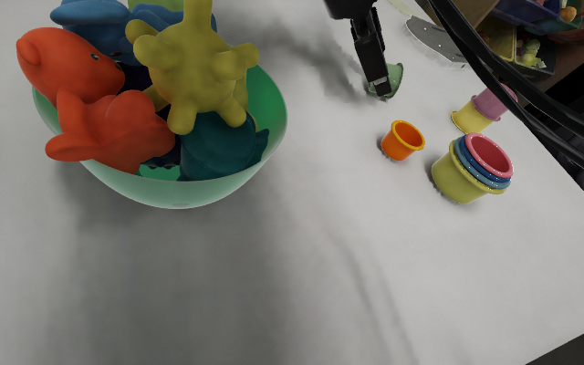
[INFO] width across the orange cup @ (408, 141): 54mm
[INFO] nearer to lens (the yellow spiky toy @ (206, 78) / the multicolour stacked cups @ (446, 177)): The yellow spiky toy
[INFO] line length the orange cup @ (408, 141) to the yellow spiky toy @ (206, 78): 308mm
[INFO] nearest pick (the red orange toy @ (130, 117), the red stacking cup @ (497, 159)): The red orange toy
